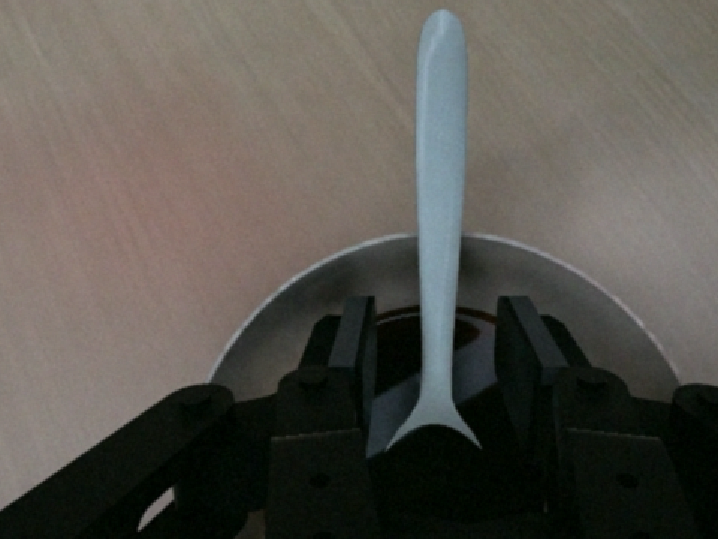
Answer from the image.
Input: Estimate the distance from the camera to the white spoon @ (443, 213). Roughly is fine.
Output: That's 13 centimeters.
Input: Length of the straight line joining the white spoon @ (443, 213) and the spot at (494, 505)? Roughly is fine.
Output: It comes to 8 centimeters.
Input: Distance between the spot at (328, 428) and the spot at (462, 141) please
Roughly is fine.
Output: Roughly 7 centimeters.
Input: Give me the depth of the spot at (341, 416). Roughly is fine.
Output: Depth: 9 centimeters.
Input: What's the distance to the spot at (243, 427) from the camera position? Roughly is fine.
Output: That's 9 centimeters.
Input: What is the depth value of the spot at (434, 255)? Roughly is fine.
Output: The depth is 13 centimeters.
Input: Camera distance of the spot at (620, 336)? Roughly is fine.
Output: About 13 centimeters from the camera.
